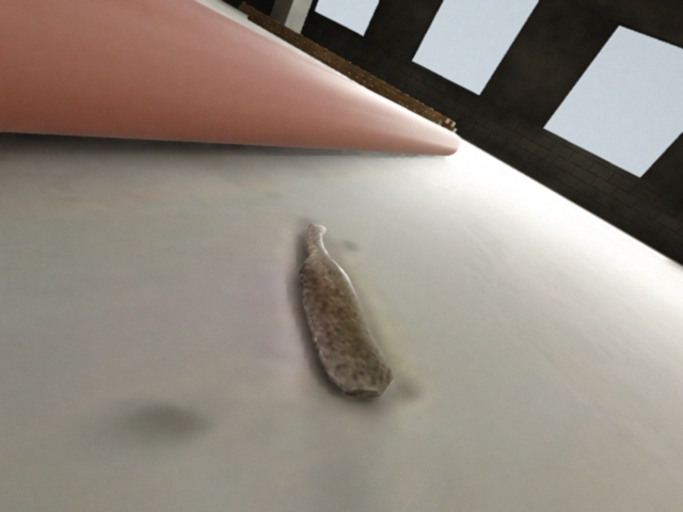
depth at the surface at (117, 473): 5.3 cm
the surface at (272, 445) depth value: 6.7 cm
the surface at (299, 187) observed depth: 19.3 cm
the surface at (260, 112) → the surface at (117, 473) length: 15.3 cm
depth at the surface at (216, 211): 12.9 cm
